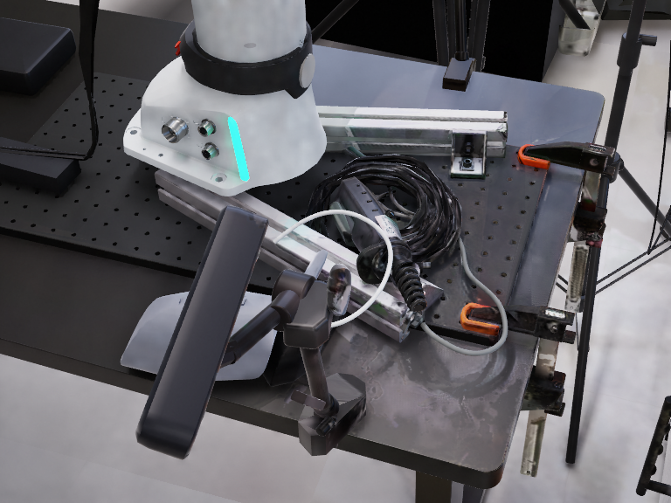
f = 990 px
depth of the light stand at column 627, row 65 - 151 centimetres
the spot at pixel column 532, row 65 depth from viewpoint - 250 centimetres
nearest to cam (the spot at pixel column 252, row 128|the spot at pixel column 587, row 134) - the spot at pixel column 252, row 128
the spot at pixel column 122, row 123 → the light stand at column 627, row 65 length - 77 centimetres
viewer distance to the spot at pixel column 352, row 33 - 265 centimetres
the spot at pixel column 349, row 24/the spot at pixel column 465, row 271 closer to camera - the spot at pixel column 465, row 271
